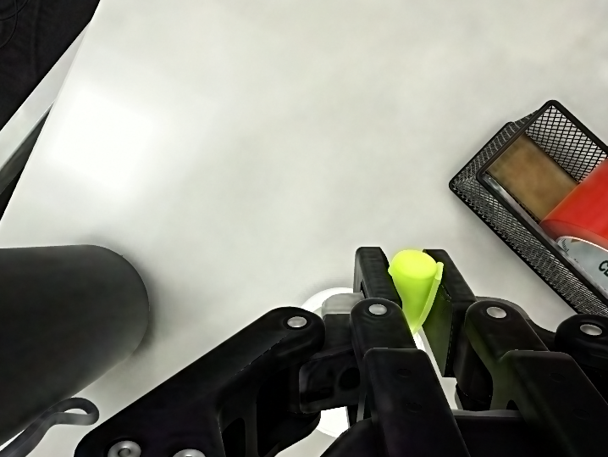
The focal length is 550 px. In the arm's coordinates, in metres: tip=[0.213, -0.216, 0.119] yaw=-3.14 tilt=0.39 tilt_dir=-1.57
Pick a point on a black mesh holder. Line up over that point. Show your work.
Black mesh holder: at (505, 137)
Where the gripper would land: (344, 254)
Gap right in the picture ≈ 0.087 m
Gap up in the picture ≈ 0.071 m
Picture right, in the arm's axes = (cos(yaw), sin(yaw)) = (cos(-3.14), sin(-3.14)) = (-1.000, -0.002)
Picture up, in the arm's axes = (-sin(yaw), cos(yaw)) = (0.002, -1.000)
Move = gap right × picture right + gap up × picture up = 0.087 × (-1.000, -0.002) + 0.071 × (0.002, -1.000) = (-0.087, -0.071) m
Goal = tip + move = (0.213, -0.216) + (-0.087, -0.071) = (0.126, -0.287) m
Length of the move = √((-0.087)² + (-0.071)²) = 0.112 m
Lined up before moving (within 0.02 m)? 0.112 ≥ 0.02, so no
